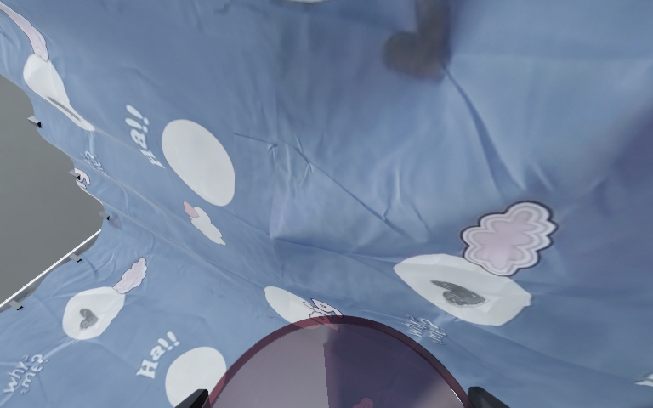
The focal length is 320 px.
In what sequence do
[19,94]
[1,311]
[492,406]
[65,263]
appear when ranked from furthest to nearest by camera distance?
[19,94]
[65,263]
[1,311]
[492,406]

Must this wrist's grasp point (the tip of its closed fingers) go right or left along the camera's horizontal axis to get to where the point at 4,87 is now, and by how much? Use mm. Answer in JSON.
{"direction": "left", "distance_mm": 1361}

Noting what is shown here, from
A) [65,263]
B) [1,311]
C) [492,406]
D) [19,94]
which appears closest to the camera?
[492,406]

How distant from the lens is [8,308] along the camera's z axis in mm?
759

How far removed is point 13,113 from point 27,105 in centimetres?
6.5

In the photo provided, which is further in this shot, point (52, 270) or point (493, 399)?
point (52, 270)

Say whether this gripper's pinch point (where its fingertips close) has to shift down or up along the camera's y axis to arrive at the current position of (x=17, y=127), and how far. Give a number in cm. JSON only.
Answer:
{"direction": "up", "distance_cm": 40.2}

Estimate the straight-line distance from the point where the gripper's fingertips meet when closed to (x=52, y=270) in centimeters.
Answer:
102.0

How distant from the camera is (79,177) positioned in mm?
734

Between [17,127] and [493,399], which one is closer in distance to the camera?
[493,399]

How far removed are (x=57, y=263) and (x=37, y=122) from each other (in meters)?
0.402

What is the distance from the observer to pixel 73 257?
0.820 m

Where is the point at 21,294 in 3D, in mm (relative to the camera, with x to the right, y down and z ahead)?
(-739, 220, 774)

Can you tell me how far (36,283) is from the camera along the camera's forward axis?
0.796m

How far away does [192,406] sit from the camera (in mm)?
82

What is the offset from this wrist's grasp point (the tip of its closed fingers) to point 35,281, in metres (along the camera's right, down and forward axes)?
(-0.728, 0.135, 0.701)

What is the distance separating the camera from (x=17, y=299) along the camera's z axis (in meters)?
0.769

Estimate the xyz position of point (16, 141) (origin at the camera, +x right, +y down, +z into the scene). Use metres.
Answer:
(-1.415, -0.285, 1.458)

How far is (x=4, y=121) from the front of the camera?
1391 millimetres

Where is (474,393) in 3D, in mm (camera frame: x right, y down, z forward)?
(41, 52, 88)

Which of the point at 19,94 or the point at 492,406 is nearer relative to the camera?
the point at 492,406

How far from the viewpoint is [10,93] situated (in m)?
1.372

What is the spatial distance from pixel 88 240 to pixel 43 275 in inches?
4.88

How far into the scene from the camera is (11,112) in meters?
1.400

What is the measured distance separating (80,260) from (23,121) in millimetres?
1104

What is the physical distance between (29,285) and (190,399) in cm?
100.0
